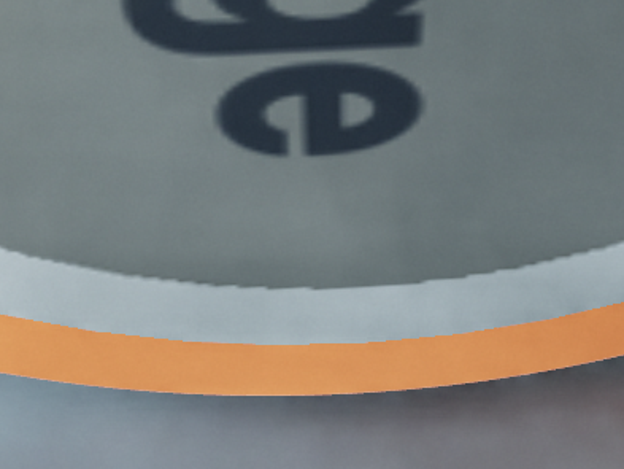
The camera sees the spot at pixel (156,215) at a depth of 10.2 centimetres.
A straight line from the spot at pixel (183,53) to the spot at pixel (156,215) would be 1.4 centimetres long.
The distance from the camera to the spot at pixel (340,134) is 9.6 centimetres.
